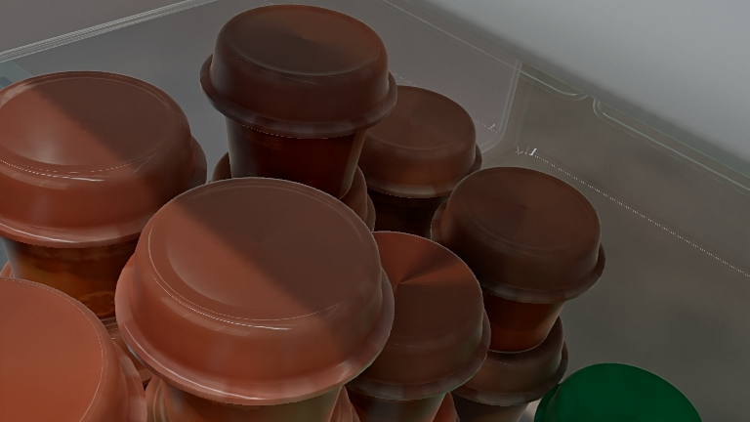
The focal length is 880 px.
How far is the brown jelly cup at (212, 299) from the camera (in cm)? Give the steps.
True span ≈ 5.9 cm
Endpoints: (114, 299), (394, 299)
Apparent span = 394 - 114 = 280 px
Depth = focal length * true span / apparent span = 880 * 5.9 / 280 = 18.5 cm
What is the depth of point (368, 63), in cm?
25.2
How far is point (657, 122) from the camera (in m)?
0.06
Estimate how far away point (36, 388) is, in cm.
14.7
